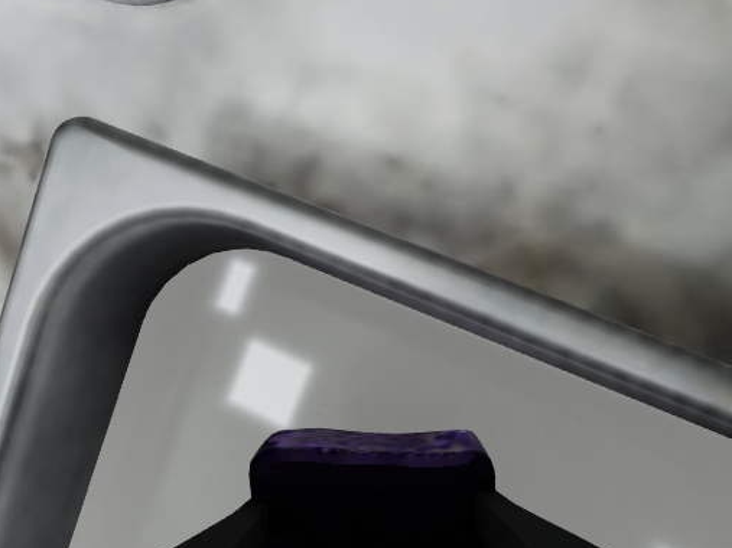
3D dist pixel 494,110 to pixel 705,325 = 10 cm
pixel 324,221 depth from viewpoint = 12 cm
pixel 705,325 depth from viewpoint = 16 cm
closer: pixel 494,110 or pixel 454,514 = pixel 454,514
pixel 293,238 depth estimate = 12 cm
pixel 65,77 depth from viewpoint = 18 cm
